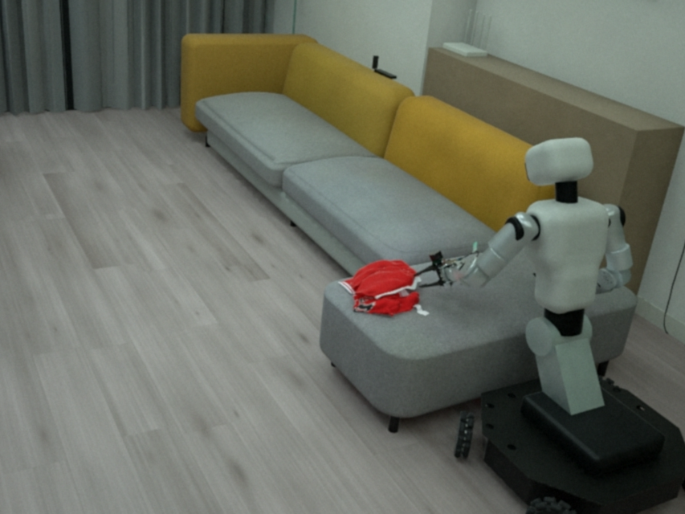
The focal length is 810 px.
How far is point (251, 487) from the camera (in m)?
2.408
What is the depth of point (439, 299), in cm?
279.6
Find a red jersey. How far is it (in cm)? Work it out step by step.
Location: (374, 306)
Endpoints: (354, 303), (419, 302)
Span in the image = √((419 - 354)² + (303 - 302)²) = 65 px
Physical span ≈ 22.0 cm
Depth = focal length · physical span / span in the image = 810 · 22.0 / 65 = 274.2 cm
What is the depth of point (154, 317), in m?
3.231
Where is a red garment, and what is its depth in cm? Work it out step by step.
Location: (381, 281)
Endpoints: (350, 286), (415, 270)
Span in the image = √((415 - 350)² + (286 - 270)²) = 67 px
Physical span ≈ 23.7 cm
Depth = focal length · physical span / span in the image = 810 · 23.7 / 67 = 286.5 cm
